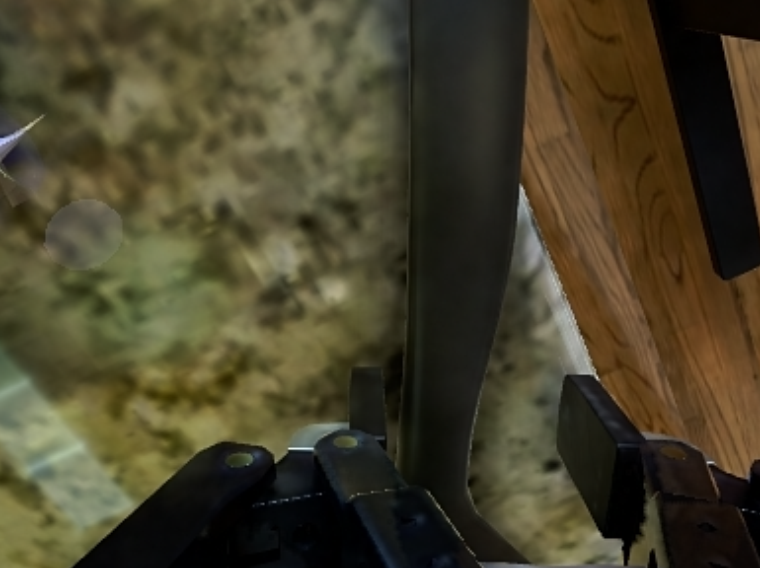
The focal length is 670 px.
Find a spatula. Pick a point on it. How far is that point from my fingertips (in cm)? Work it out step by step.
Where the fingertips would meet: at (469, 405), depth: about 16.9 cm
Spatula: at (456, 178), depth: about 13.5 cm
Ahead = object depth - fingertip depth = 13.5 - 16.9 = -3.4 cm
Right of the fingertips: about -0.7 cm
Down from the fingertips: about -5.3 cm
Total distance = sqrt(ahead^2 + right^2 + down^2) = sqrt((-3.4)^2 + (-0.7)^2 + (-5.3)^2) = 6.3 cm
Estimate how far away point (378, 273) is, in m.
0.158
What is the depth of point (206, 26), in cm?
13.3
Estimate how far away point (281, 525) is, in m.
0.112
